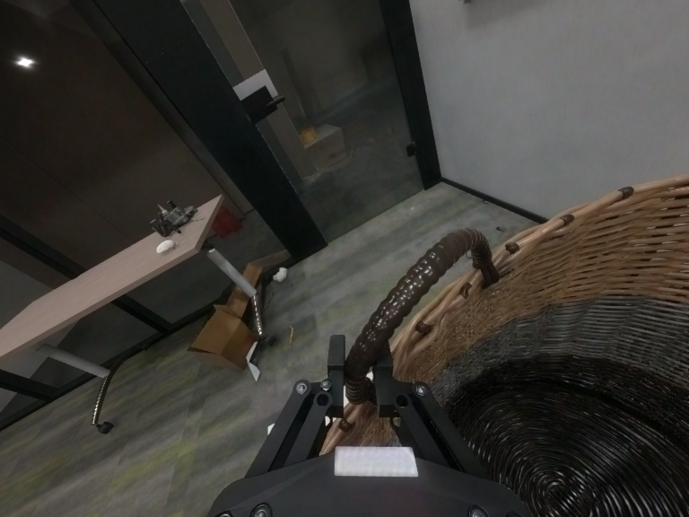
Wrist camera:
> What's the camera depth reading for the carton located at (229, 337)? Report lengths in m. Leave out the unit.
1.261
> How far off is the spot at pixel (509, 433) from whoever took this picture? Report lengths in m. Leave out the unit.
0.316
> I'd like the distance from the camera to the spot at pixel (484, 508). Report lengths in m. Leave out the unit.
0.067
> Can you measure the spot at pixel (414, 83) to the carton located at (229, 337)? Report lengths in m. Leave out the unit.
1.835
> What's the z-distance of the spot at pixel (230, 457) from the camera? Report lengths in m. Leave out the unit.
1.008
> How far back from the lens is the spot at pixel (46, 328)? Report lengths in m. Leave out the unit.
0.988
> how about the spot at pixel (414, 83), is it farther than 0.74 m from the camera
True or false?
true
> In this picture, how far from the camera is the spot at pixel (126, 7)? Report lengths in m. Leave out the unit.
0.993
